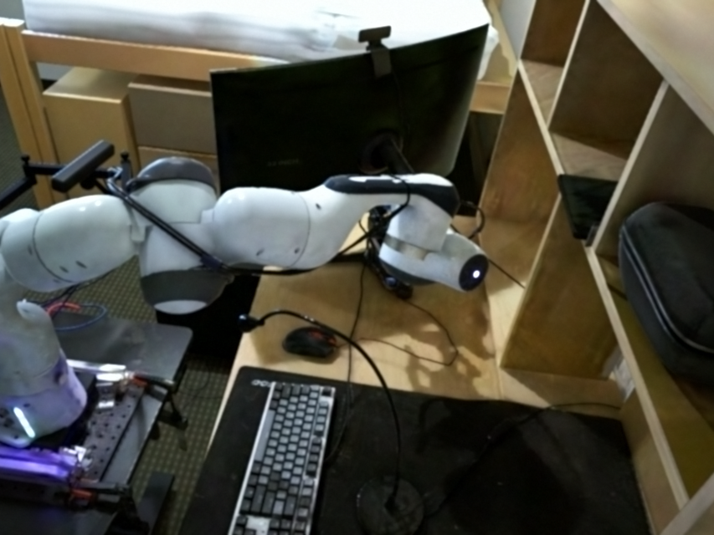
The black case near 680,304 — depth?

62.3 cm

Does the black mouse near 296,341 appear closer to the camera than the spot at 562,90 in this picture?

No

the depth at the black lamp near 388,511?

100.6 cm

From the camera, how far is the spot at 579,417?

120.6 cm

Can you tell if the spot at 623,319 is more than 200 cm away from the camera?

No

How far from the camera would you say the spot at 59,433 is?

105.0 cm

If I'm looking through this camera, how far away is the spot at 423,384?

126.1 cm

